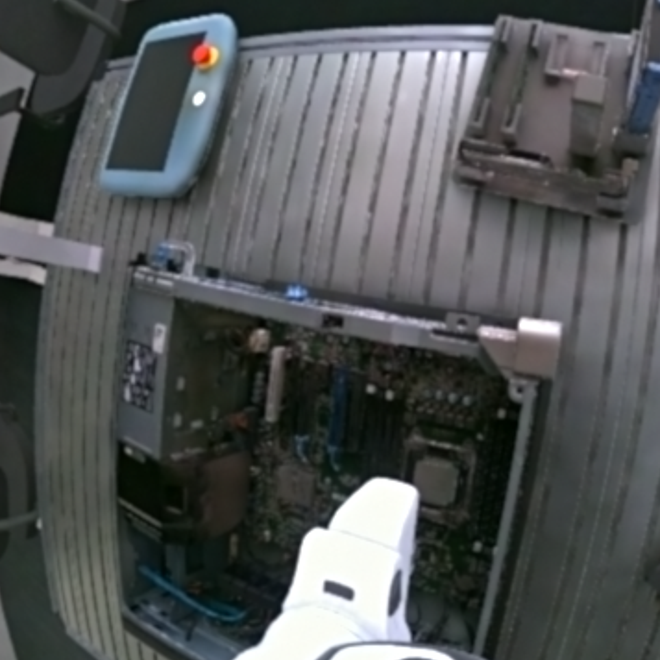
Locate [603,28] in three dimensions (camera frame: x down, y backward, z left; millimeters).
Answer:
(-902, -1106, -788)

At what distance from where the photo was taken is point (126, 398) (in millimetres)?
492

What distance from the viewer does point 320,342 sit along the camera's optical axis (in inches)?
21.71

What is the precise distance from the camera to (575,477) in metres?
0.45

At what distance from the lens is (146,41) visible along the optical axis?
2.289 ft

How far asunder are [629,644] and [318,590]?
0.41 metres

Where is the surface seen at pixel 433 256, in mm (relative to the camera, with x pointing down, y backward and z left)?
(-81, -529, -114)

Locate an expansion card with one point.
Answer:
(544, 174)

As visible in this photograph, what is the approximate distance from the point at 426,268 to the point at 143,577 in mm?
511

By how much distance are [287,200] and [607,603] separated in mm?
617

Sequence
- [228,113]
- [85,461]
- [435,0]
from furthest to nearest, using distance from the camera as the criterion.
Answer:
[435,0] → [85,461] → [228,113]

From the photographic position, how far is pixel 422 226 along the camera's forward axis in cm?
52.2

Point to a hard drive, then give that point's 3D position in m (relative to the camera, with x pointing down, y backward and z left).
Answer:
(649,39), at (-0.225, -0.275, -0.241)

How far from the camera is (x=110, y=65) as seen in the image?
0.80 metres

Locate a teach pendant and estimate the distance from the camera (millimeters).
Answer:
(178, 115), 643 millimeters

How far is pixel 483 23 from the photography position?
1.28 meters

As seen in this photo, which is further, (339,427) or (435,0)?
(435,0)

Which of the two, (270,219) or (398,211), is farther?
(270,219)

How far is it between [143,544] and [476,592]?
0.38 m

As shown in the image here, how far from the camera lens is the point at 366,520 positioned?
1.067 feet
